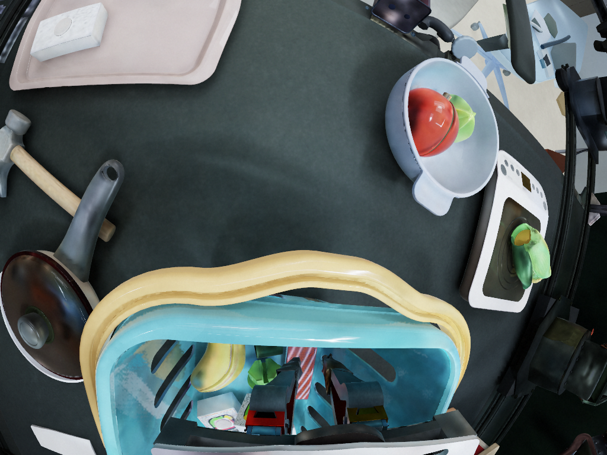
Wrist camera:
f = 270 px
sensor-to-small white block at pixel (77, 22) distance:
12.1 centimetres.
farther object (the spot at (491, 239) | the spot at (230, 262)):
The spot at (491, 239).
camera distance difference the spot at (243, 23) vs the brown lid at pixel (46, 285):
5.8 centimetres.
